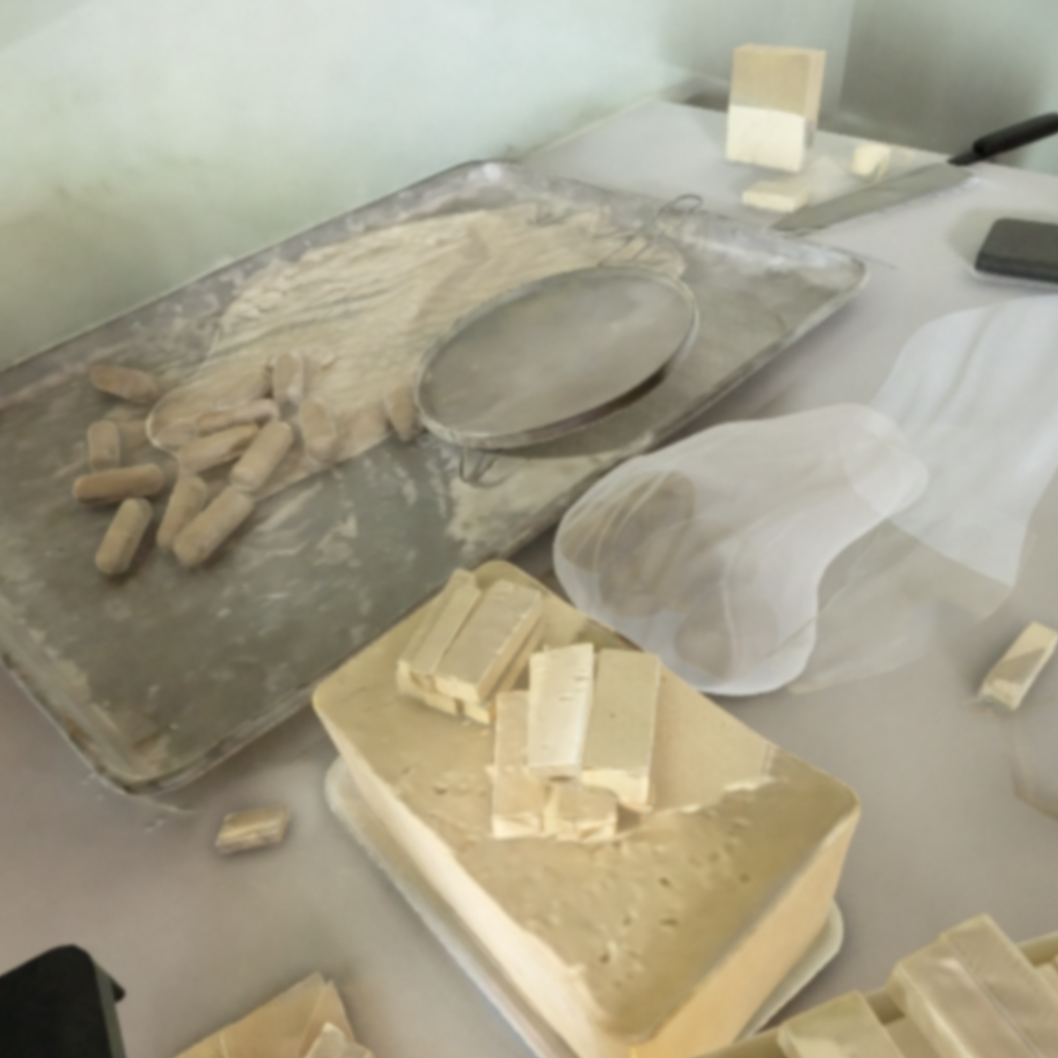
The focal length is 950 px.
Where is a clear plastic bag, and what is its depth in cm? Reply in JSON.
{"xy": [953, 433], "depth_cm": 41.0}
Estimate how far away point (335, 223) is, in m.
0.850
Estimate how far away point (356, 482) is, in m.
0.591
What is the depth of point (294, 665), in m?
0.481
